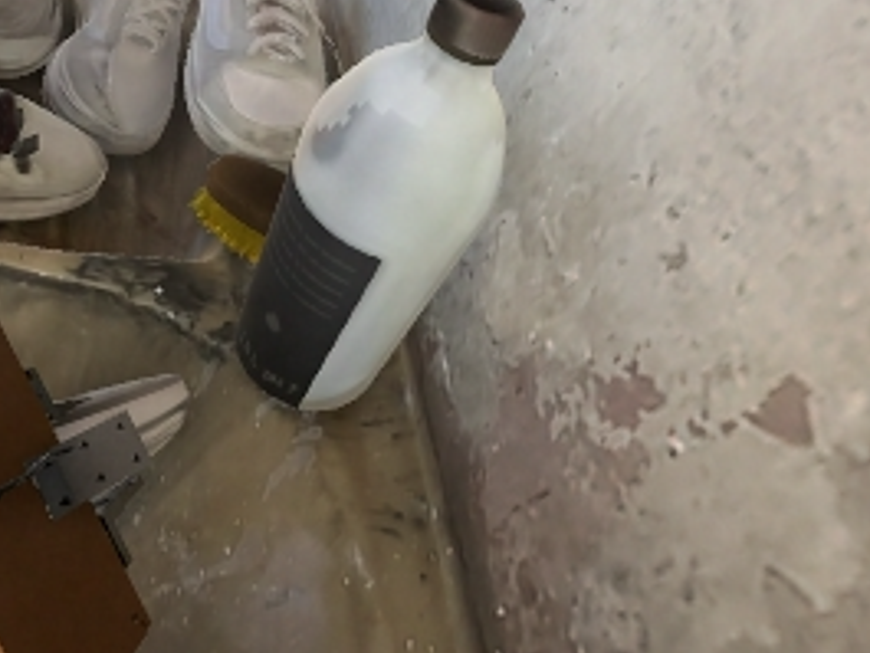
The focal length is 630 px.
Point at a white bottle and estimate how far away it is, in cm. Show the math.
Pixel: (346, 264)
Edge pixels: (288, 174), (455, 265)
Size in pixels = √((455 − 288)² + (265 − 174)²) = 190 px
True size ≈ 8.6 cm
Distance = focal length × true size ÷ size in pixels = 630 × 8.6 ÷ 190 = 28.5 cm
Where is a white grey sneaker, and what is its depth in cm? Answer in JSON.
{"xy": [261, 60], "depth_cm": 47.4}
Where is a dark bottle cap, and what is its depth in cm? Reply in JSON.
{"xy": [477, 21], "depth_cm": 22.1}
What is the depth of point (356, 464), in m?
0.371
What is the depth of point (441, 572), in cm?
33.7
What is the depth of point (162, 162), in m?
0.580
